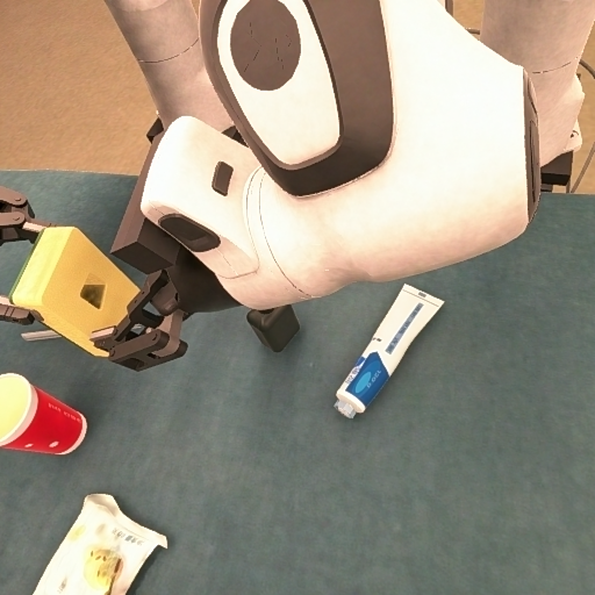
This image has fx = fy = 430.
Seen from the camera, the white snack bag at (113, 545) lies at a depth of 43.6cm.
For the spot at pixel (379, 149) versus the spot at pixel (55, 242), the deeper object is the spot at pixel (55, 242).
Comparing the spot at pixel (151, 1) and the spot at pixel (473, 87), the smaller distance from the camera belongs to the spot at pixel (473, 87).
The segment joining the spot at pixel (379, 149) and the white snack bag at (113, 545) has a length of 45.8cm.
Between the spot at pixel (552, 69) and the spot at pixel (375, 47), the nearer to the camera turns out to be the spot at pixel (375, 47).
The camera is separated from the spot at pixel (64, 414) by 49.5cm.
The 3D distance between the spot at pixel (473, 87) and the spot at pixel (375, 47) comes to 4.2cm.
